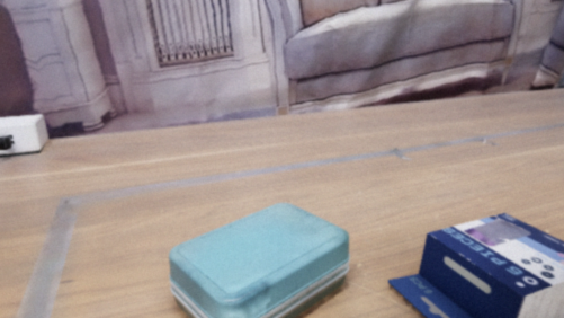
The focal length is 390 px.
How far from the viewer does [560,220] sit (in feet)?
1.311

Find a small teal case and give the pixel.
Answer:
[289, 256]

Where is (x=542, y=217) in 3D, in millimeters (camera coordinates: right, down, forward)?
(264, 59, 406)

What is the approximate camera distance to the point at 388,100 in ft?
2.979

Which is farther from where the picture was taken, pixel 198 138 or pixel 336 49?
pixel 336 49

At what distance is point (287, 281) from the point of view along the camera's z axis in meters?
0.245

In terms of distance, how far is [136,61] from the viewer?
669 mm

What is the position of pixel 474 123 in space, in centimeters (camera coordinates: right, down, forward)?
(35.9, -6.6, 74.4)

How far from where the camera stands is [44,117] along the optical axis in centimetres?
64.6

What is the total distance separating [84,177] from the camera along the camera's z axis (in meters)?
0.498

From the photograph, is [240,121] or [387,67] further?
[387,67]

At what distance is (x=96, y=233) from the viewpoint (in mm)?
368

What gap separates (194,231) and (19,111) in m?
0.460

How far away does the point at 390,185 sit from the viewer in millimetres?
478

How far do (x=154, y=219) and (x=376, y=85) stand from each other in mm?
627

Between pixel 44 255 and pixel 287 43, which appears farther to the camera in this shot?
pixel 287 43

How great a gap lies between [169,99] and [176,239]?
41.6 cm

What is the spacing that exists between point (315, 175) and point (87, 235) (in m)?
0.276
